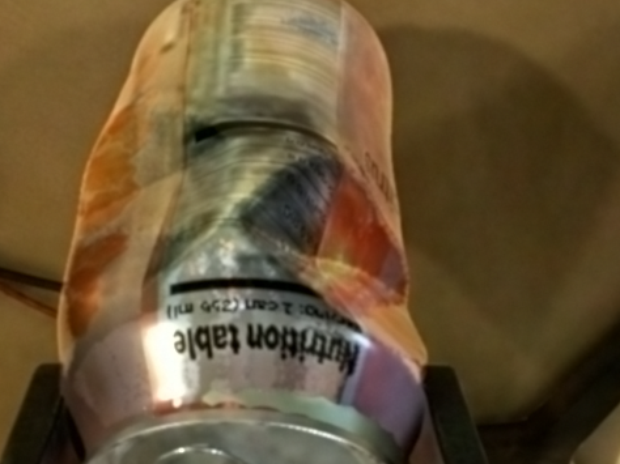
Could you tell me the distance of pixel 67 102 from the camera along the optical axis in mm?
268

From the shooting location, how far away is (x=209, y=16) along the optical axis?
178 millimetres

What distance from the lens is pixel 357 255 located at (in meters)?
0.162

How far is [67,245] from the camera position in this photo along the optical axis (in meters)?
0.317

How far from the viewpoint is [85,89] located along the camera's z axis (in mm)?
264

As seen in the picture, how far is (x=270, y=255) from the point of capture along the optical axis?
12.9 cm

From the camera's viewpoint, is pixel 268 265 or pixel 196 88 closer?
pixel 268 265

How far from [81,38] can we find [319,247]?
0.138 m

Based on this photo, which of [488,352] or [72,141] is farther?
[488,352]

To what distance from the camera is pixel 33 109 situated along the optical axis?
0.883ft

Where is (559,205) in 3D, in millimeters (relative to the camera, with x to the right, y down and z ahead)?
(93, -10, 313)

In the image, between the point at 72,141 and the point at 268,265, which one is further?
the point at 72,141

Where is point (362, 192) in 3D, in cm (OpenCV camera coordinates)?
(1.0, -0.8, 16.2)

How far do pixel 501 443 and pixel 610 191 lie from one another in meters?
0.159

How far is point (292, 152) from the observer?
14.8cm

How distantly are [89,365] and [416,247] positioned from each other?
212 mm
